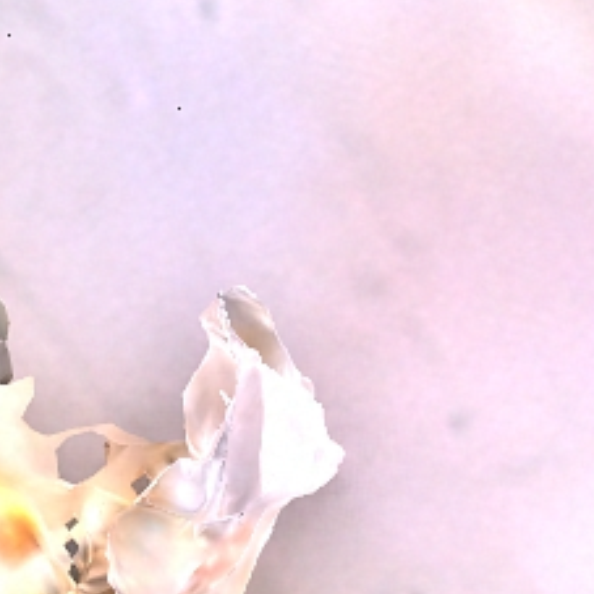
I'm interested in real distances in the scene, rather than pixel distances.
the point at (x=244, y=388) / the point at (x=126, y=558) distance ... 2.2 cm.
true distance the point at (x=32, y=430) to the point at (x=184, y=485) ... 6.1 cm.
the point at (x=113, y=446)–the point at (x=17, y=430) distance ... 1.1 cm.
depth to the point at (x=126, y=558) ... 52.0 cm.
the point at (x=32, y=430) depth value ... 57.4 cm.
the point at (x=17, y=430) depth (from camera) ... 57.1 cm.
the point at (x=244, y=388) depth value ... 51.9 cm.
